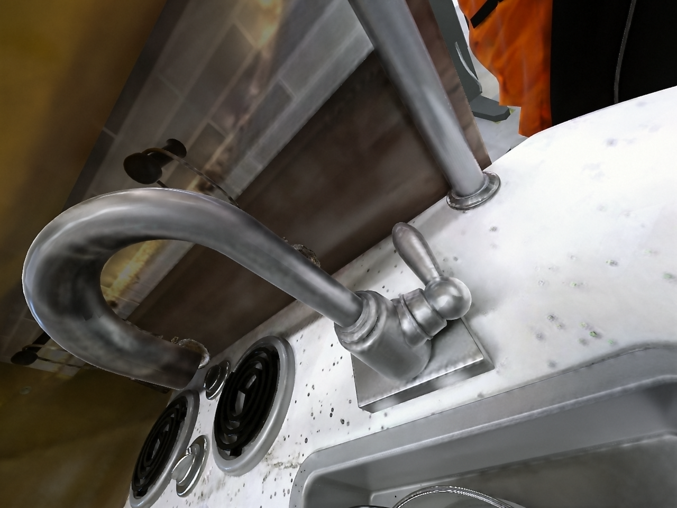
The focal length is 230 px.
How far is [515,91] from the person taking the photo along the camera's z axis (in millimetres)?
397

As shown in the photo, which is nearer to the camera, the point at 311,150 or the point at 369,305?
the point at 369,305

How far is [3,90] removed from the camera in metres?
0.084

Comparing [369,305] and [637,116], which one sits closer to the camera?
[369,305]

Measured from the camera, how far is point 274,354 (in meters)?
0.260

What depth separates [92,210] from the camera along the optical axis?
0.238 feet

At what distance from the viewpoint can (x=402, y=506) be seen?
120mm

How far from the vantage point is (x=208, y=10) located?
0.125 metres

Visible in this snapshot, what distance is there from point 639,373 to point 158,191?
0.674 ft

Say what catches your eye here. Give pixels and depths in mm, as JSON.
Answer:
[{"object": "faucet", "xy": [80, 311], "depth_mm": 89}, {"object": "stove knob", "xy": [186, 471], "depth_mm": 252}, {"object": "tap lever", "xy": [442, 307], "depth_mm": 123}]

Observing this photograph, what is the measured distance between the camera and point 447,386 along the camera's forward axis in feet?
0.471

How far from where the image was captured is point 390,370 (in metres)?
0.133

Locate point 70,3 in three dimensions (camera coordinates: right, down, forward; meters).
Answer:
(-0.097, -0.090, 0.082)

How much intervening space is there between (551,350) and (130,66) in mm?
285

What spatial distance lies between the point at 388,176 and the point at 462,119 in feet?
0.244

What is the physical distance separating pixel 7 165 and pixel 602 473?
1.148 ft

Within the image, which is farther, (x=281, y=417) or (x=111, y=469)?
(x=111, y=469)

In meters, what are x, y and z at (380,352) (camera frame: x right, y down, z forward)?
(0.023, 0.053, 0.123)
